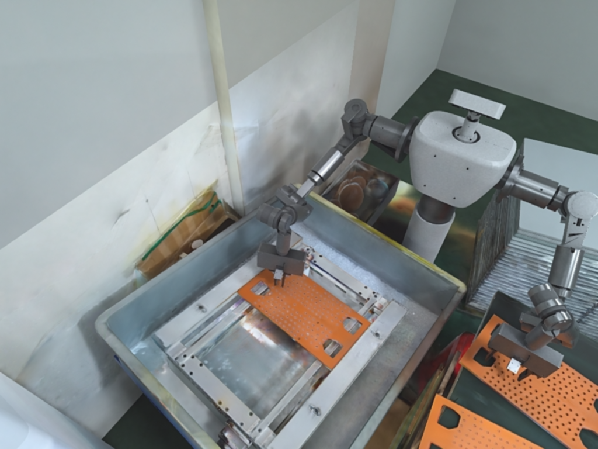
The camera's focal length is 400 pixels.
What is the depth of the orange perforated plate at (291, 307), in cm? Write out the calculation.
Physical span ≈ 44.4 cm
Edge pixels: (260, 272), (351, 347)
Span in pixels = √((351 - 260)² + (347 - 272)²) = 118 px
Distance = focal length · physical span / span in pixels = 400 · 44.4 / 118 = 150.5 cm
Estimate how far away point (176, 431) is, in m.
1.895
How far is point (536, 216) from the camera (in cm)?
173.5
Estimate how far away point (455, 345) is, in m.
1.752
